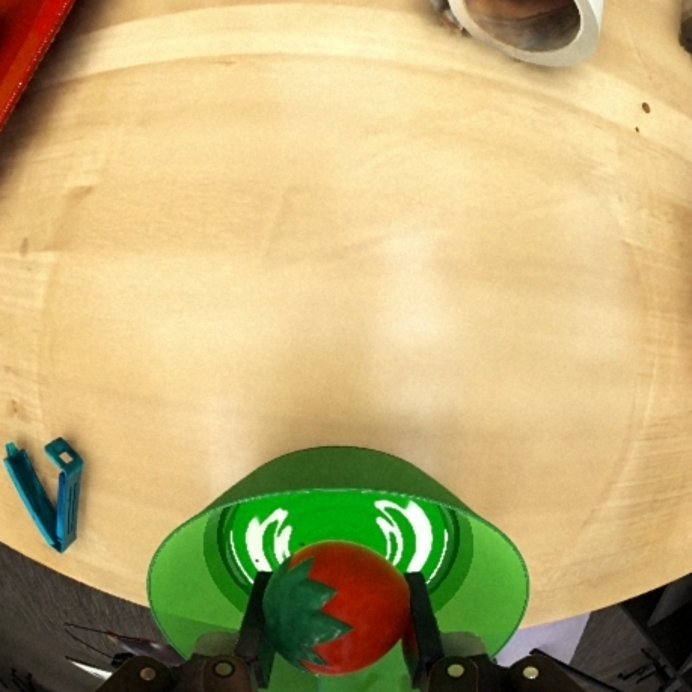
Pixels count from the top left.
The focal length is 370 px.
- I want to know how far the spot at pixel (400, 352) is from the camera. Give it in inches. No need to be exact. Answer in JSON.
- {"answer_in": 5}
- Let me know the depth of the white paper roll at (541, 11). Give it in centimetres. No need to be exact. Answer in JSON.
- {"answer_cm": 9}
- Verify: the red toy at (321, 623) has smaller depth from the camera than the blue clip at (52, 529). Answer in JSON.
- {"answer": true}
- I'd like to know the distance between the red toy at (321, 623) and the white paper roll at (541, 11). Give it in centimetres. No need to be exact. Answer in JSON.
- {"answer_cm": 22}
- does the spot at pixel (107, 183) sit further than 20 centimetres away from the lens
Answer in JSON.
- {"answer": false}
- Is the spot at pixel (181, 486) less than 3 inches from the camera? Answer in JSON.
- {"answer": false}
